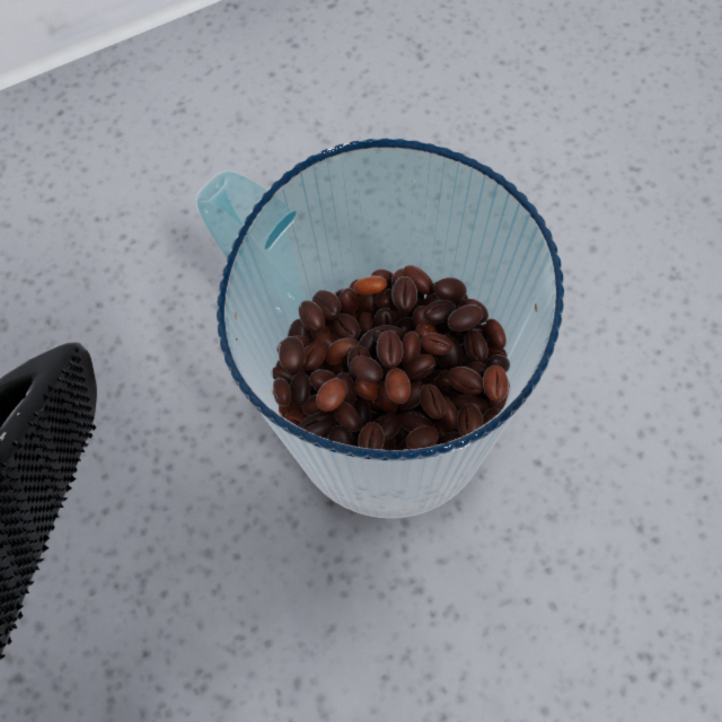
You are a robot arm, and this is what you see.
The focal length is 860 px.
To be in line with the spot at (187, 434), the fingertips should slide 8 centimetres to the left.
Only counting the approach direction, the spot at (632, 191) is forward of the fingertip plane by 22 centimetres.
The gripper's remaining advance to be level with the clear blue cup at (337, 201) is 12 centimetres.
Looking through the camera, the spot at (170, 248) is about 34 centimetres away.
